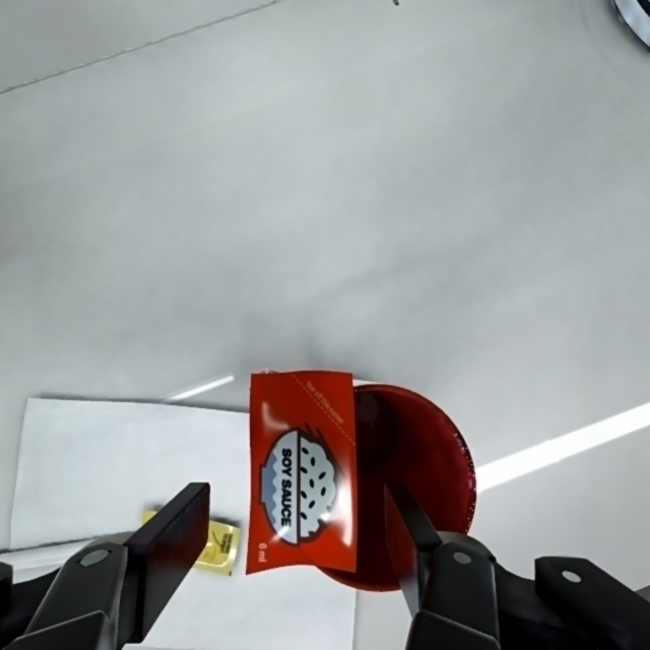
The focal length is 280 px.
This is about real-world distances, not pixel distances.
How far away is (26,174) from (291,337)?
0.285 m

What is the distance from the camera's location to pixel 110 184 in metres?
0.256

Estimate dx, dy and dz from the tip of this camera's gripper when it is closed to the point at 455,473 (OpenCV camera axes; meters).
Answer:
(0.075, 0.005, 0.032)

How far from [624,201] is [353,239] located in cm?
24.6

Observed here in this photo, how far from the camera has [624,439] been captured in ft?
0.776

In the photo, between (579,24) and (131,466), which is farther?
(579,24)

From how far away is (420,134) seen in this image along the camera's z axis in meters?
0.260

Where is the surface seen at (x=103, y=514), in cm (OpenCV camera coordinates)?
(-18.1, 15.4, 23.0)

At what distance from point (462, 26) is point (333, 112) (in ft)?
0.495

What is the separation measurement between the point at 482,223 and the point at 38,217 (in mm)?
399

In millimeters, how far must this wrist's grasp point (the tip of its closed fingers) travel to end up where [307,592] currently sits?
184

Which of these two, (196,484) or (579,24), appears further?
(579,24)

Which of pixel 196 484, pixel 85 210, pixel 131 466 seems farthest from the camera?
pixel 85 210

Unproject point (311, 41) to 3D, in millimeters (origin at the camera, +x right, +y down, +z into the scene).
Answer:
(-13, -270, 268)

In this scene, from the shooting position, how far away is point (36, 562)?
8.83 inches

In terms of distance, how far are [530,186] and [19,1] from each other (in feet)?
1.437

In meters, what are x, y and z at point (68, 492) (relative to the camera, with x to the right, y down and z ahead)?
(-0.210, 0.137, 0.231)

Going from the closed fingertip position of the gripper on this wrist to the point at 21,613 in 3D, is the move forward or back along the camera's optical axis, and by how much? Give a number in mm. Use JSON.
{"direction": "back", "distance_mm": 56}

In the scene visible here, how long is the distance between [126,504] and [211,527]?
74mm

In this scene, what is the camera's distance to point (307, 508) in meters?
0.121

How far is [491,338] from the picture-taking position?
0.244 metres

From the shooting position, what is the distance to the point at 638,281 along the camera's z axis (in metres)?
0.248

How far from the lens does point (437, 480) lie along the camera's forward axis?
0.512 feet

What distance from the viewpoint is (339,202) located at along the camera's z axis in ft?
0.834

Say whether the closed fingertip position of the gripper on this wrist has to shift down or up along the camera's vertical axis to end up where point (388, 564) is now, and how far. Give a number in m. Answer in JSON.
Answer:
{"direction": "down", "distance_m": 0.045}

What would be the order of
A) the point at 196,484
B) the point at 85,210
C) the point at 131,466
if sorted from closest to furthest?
the point at 196,484, the point at 131,466, the point at 85,210
